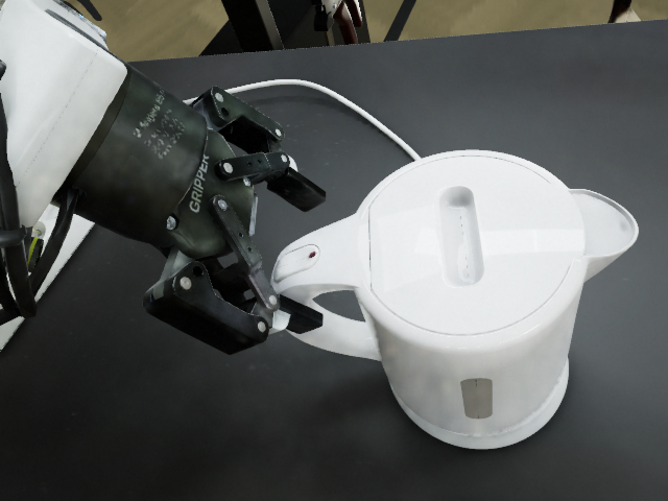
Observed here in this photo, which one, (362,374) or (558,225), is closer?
(558,225)

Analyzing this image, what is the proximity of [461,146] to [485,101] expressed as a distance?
66 millimetres

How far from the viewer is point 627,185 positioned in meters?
0.46

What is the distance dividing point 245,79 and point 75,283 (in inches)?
12.58

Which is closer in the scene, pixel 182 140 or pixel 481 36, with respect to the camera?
pixel 182 140

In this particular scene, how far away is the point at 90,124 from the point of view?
0.17 meters

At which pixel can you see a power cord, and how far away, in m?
(399, 142), 0.543 m

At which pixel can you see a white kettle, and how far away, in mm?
(415, 252), 268 mm

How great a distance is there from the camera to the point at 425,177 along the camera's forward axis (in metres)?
0.29

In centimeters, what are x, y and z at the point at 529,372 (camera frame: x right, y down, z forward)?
(10.3, 6.4, 27.6)

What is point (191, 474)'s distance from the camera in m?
0.41

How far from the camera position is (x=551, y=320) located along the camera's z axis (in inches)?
9.37

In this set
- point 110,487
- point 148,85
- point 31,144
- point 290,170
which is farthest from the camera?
point 110,487

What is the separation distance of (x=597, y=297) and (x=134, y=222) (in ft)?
1.16

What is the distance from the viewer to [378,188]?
0.982 feet

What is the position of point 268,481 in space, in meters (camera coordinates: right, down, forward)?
(-0.050, 0.177, 0.399)

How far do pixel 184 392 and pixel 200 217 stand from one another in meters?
0.24

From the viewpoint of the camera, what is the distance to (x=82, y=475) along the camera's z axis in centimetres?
43.5

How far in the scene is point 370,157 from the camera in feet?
1.80
